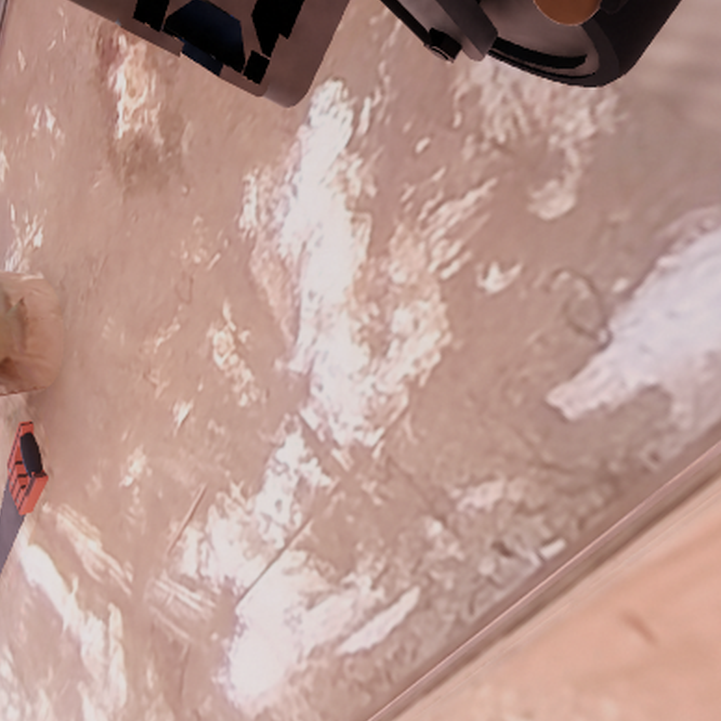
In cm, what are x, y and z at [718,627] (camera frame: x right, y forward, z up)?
(11.4, 17.9, -8.7)

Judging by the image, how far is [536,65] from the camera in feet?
0.99

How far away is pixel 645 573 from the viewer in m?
0.19

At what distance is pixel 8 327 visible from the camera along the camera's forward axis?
25.43 inches

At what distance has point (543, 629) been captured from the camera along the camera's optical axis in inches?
8.21

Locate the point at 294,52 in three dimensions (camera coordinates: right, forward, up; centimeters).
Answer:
(-1.4, 9.1, 5.8)

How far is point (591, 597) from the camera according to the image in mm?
198

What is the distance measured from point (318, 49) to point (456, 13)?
16.6 centimetres

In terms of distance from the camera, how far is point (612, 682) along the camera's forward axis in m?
0.20

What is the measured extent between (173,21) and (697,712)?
10.05 inches

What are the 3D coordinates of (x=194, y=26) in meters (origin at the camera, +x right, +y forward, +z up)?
(-0.033, 0.091, 0.065)

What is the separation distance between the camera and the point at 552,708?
20.8 centimetres

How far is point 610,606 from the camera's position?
0.20 m

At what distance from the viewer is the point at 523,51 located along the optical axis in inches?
11.98
